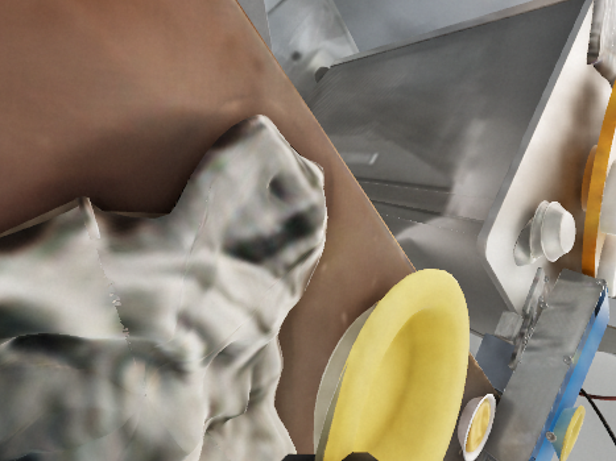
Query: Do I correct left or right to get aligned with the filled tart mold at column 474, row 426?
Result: Right
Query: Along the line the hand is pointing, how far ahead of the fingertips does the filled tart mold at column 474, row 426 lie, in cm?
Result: Approx. 23.2 cm
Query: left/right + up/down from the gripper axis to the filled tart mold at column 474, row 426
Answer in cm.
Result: 17.7 cm right, then 23.4 cm down
